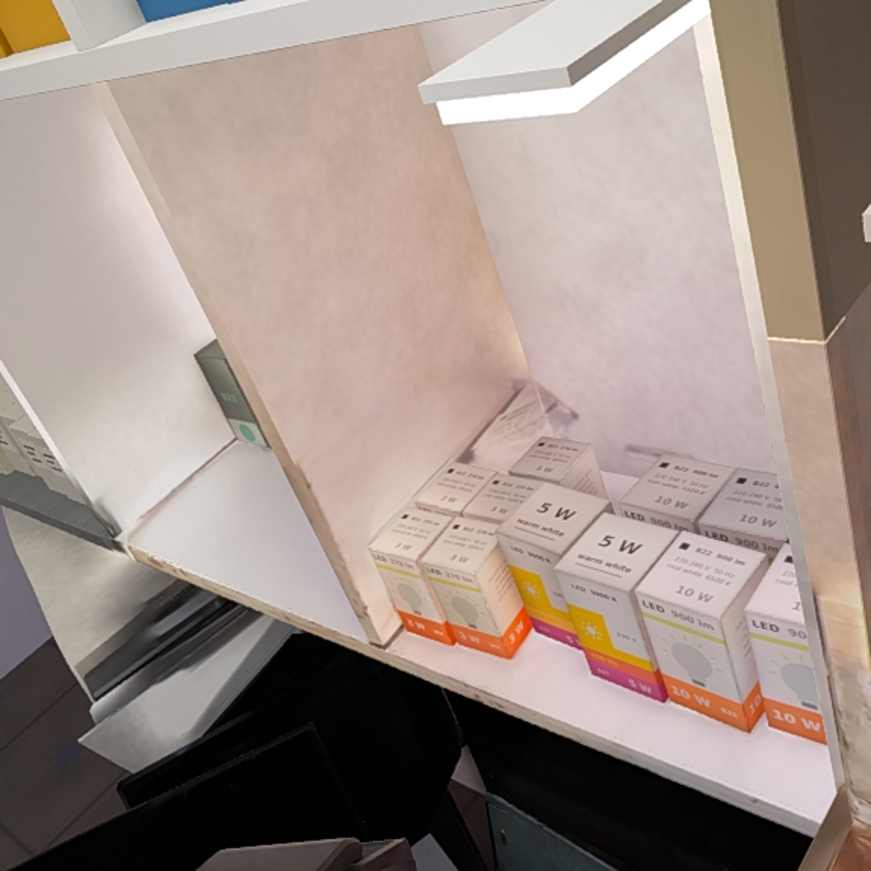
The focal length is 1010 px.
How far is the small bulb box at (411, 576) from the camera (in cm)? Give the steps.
Actual span ≈ 10.7 cm
Edges: (409, 508), (413, 633)
Span in the image = sqrt((413 - 409)^2 + (633 - 508)^2) = 125 px
Depth = focal length * actual span / span in the image = 1010 * 10.7 / 125 = 86.5 cm
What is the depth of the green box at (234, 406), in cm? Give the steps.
Actual span ≈ 13.1 cm
Edges: (204, 346), (253, 444)
Span in the image = sqrt((253 - 204)^2 + (444 - 346)^2) = 110 px
Depth = focal length * actual span / span in the image = 1010 * 13.1 / 110 = 120.3 cm
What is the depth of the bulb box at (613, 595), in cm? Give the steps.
Actual span ≈ 12.3 cm
Edges: (607, 680), (619, 515)
Span in the image = sqrt((619 - 607)^2 + (680 - 515)^2) = 165 px
Depth = focal length * actual span / span in the image = 1010 * 12.3 / 165 = 75.3 cm
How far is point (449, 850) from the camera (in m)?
1.531
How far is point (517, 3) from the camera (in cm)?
38.9
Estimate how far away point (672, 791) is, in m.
1.045
